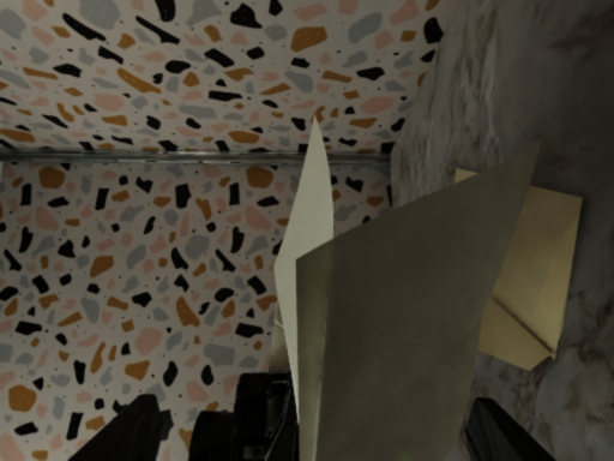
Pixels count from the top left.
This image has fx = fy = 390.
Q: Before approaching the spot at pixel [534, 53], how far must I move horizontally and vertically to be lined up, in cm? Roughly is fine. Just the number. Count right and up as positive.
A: [16, 6]
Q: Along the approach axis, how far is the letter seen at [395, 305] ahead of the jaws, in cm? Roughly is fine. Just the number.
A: 3
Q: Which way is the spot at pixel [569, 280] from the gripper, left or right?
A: right
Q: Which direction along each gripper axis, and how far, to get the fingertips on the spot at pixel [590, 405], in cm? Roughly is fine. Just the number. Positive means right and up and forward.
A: [16, -11, 9]
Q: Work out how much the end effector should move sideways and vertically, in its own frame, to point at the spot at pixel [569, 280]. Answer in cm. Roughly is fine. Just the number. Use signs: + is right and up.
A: [16, -6]
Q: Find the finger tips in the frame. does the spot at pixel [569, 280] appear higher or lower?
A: higher
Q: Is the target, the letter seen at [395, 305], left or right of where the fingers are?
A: right
